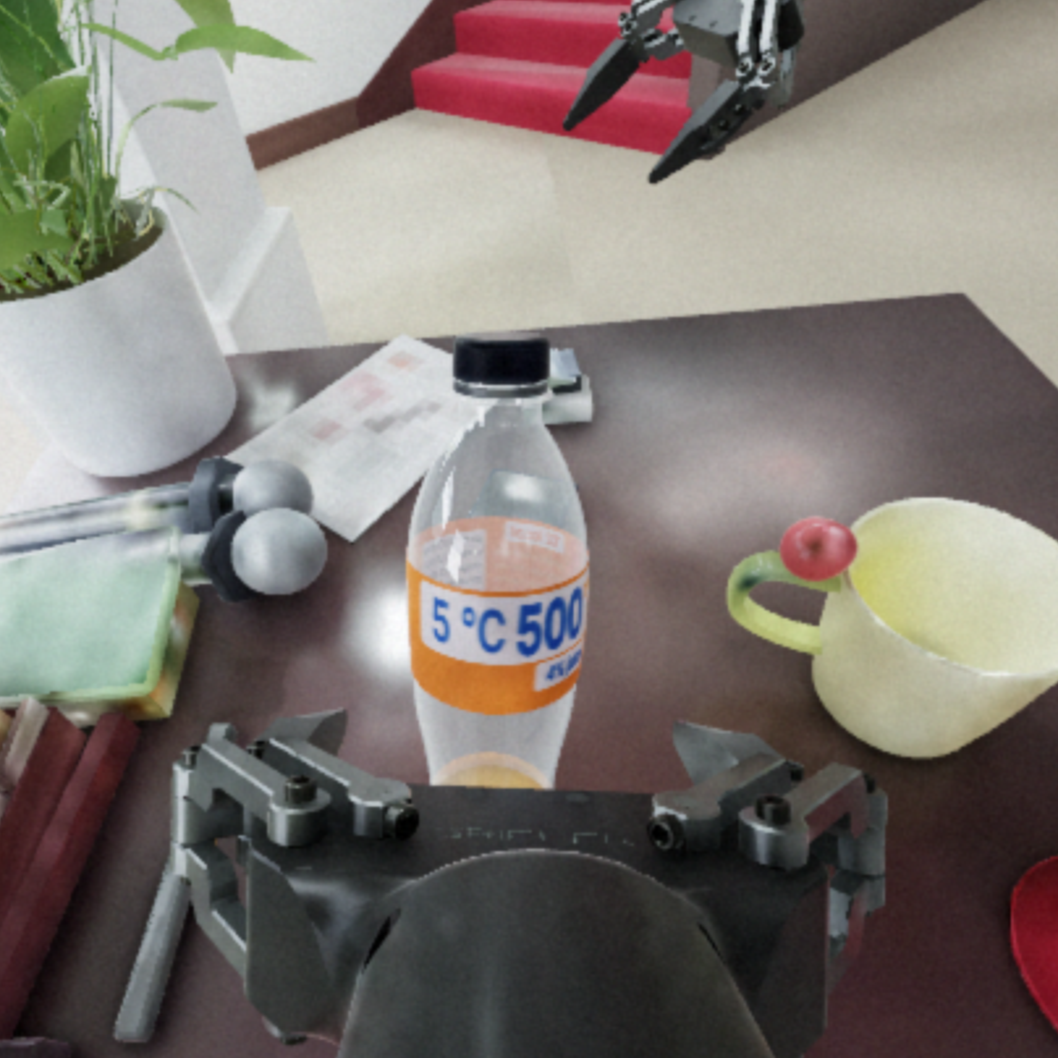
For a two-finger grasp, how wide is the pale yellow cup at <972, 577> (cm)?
Approximately 12cm.
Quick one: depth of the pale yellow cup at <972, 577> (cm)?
Approximately 33cm.
